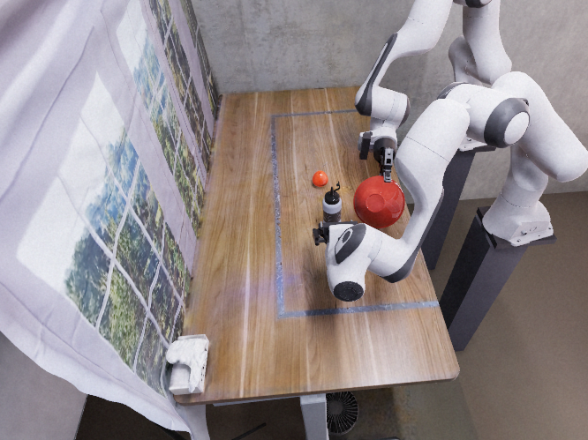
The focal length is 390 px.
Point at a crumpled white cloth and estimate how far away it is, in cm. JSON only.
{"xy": [192, 347], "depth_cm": 97.4}
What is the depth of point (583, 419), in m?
1.722
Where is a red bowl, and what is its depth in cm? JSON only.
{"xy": [380, 203], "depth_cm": 116.5}
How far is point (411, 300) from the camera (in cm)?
113.9
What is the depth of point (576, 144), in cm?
96.2
